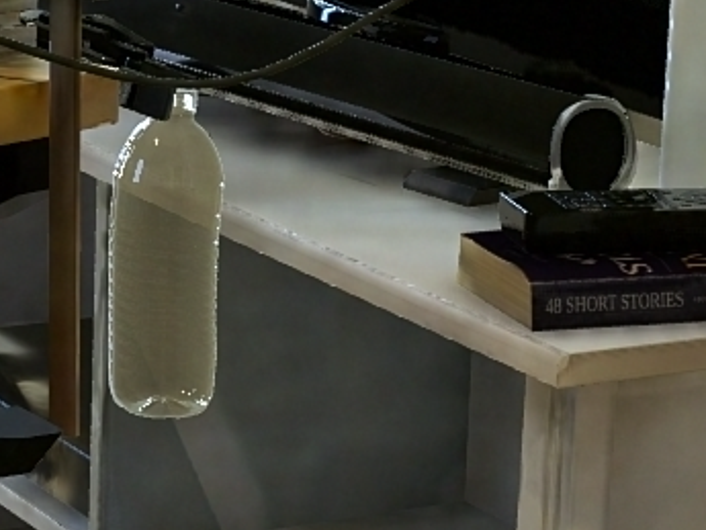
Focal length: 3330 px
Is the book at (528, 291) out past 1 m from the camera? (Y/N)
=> Y
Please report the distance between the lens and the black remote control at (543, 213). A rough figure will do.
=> Somewhere near 1.8 m.
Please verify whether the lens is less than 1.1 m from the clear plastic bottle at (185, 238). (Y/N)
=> N
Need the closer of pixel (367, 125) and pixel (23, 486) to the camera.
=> Pixel (367, 125) sits closer.
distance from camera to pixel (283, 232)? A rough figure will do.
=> Around 2.0 m.
